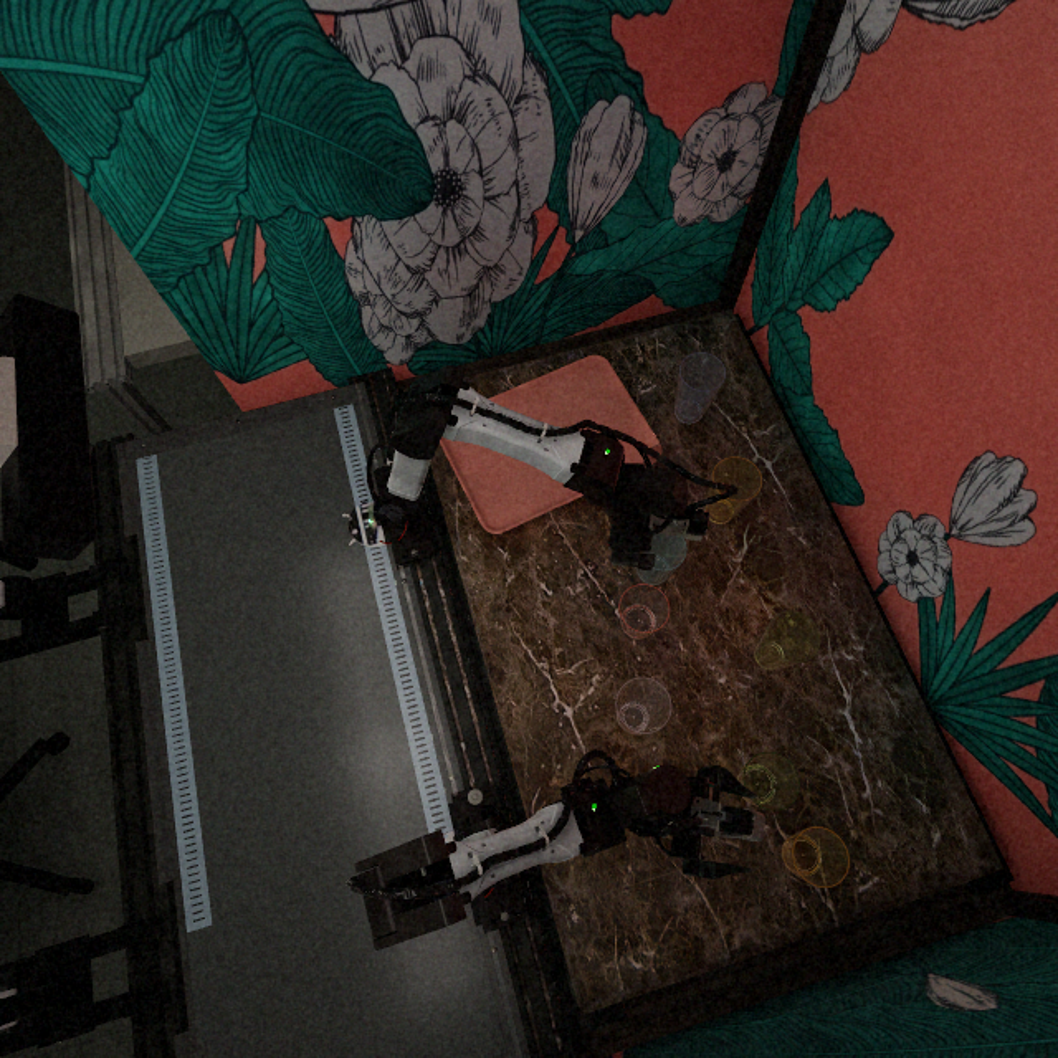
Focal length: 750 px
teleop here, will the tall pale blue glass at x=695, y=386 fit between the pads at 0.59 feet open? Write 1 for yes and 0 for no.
1
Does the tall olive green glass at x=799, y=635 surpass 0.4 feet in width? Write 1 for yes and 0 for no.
0
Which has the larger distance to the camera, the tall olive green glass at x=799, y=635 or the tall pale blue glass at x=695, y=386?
The tall pale blue glass is further away.
